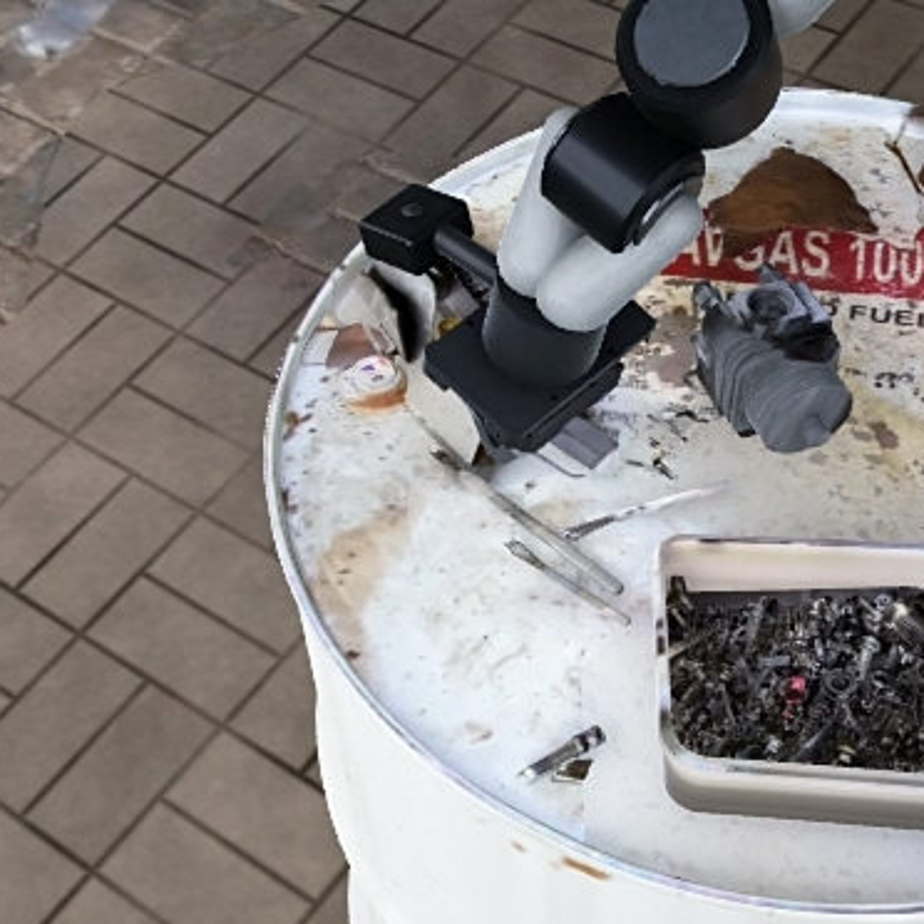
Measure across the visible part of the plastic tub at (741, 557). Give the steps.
Real size ≈ 14.3 cm
Edge pixels: (812, 821), (823, 539)
Apparent size = √((823 − 812)² + (821 − 539)²) = 282 px
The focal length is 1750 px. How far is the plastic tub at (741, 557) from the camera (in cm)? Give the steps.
Depth = focal length × real size / apparent size = 1750 × 14.3 / 282 = 88.7 cm
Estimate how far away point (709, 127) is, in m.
0.735
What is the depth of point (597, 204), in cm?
75.5
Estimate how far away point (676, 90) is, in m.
0.717
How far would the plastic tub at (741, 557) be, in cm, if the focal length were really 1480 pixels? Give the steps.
Depth = focal length × real size / apparent size = 1480 × 14.3 / 282 = 75.0 cm
